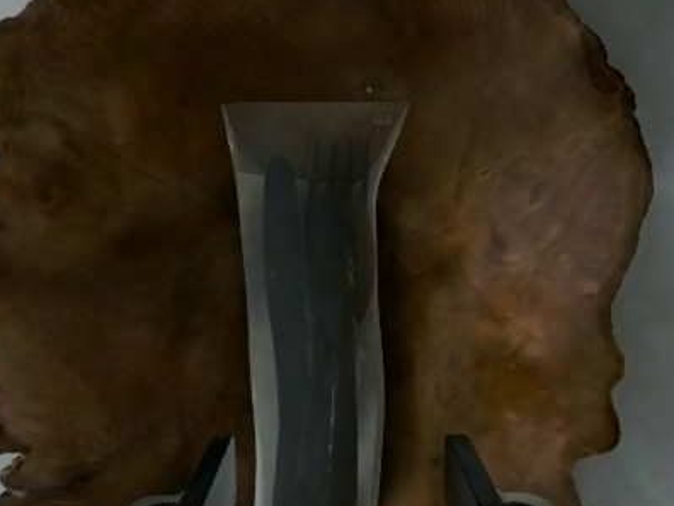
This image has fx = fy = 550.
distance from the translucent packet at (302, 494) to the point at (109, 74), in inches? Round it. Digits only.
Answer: 6
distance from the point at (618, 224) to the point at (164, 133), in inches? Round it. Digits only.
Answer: 6
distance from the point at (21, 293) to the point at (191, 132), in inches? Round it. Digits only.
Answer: 3
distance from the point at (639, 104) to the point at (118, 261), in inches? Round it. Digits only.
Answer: 8
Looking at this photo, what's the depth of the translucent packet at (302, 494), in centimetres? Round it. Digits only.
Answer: 19
